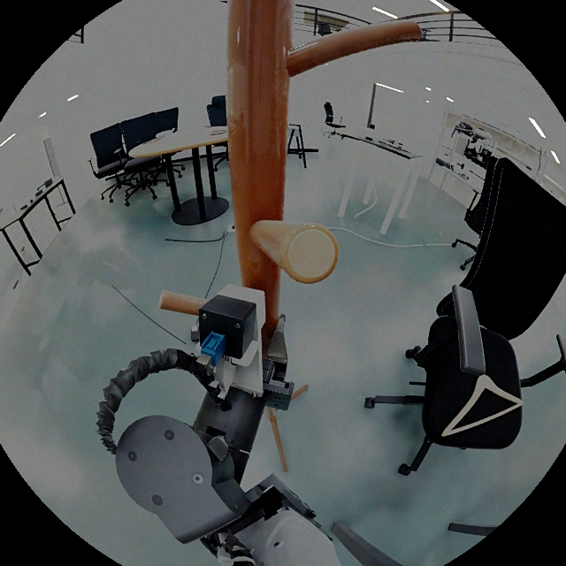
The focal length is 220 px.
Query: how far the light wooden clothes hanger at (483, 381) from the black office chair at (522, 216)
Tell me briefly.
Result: Roughly 56.7 cm in a straight line.
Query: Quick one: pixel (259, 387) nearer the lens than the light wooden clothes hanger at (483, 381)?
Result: yes
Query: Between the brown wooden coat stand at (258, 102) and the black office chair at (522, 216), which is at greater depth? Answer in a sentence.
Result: The black office chair is more distant.
